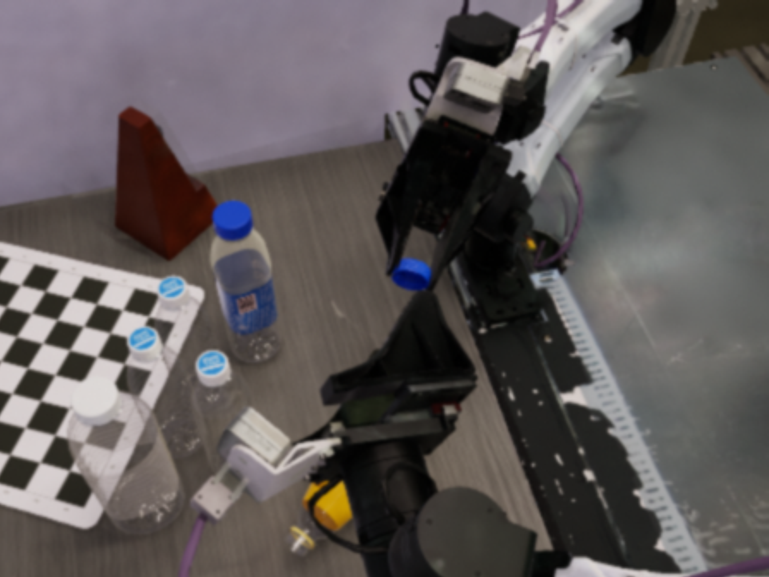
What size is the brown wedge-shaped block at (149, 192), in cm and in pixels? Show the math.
Physical size ≈ 15.2 cm
Edges: (116, 151), (190, 243)
Apparent size = √((190 − 116)² + (243 − 151)²) = 118 px
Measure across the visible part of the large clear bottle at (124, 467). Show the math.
Physical size ≈ 7.8 cm
Edges: (89, 485), (166, 446)
Apparent size = √((166 − 89)² + (485 − 446)²) = 86 px
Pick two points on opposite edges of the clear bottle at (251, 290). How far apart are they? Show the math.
Physical size ≈ 5.9 cm
Edges: (219, 298), (272, 286)
Apparent size = √((272 − 219)² + (298 − 286)²) = 54 px
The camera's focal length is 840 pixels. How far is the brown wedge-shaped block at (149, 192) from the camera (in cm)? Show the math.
Distance from the camera = focal length × physical size / apparent size = 840 × 15.2 / 118 = 108.2 cm
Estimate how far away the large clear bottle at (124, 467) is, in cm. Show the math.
Distance from the camera = focal length × physical size / apparent size = 840 × 7.8 / 86 = 76.2 cm
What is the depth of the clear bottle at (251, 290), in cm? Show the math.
Distance from the camera = focal length × physical size / apparent size = 840 × 5.9 / 54 = 91.8 cm
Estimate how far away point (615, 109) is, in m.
1.242
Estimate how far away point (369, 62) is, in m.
1.177
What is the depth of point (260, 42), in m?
1.111
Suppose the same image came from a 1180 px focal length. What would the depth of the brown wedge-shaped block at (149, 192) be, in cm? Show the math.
Distance from the camera = focal length × physical size / apparent size = 1180 × 15.2 / 118 = 152.0 cm
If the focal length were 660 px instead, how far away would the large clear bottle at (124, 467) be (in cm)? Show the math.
Distance from the camera = focal length × physical size / apparent size = 660 × 7.8 / 86 = 59.9 cm
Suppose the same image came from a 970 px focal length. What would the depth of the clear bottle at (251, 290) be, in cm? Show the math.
Distance from the camera = focal length × physical size / apparent size = 970 × 5.9 / 54 = 106.0 cm
